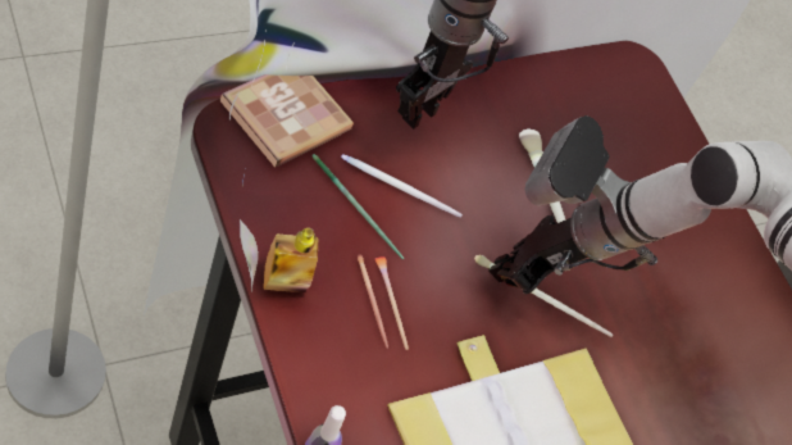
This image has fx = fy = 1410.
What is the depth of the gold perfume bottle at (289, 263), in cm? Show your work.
Physical span ≈ 5.1 cm
Opposite edges: (266, 261), (316, 266)
Apparent span = sqrt((316 - 266)^2 + (266 - 261)^2) = 50 px
Depth = focal length * physical span / apparent span = 1410 * 5.1 / 50 = 143.8 cm
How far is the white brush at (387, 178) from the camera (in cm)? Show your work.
Physical span ≈ 14.4 cm
Opposite edges: (342, 156), (461, 215)
Apparent span = sqrt((461 - 342)^2 + (215 - 156)^2) = 133 px
Depth = focal length * physical span / apparent span = 1410 * 14.4 / 133 = 152.7 cm
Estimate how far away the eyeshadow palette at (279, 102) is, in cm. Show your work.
Physical span ≈ 10.5 cm
Opposite edges: (258, 76), (316, 147)
Apparent span = sqrt((316 - 258)^2 + (147 - 76)^2) = 92 px
Depth = focal length * physical span / apparent span = 1410 * 10.5 / 92 = 160.9 cm
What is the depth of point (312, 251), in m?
1.37
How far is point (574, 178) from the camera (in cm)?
126.7
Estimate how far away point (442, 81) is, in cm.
139.4
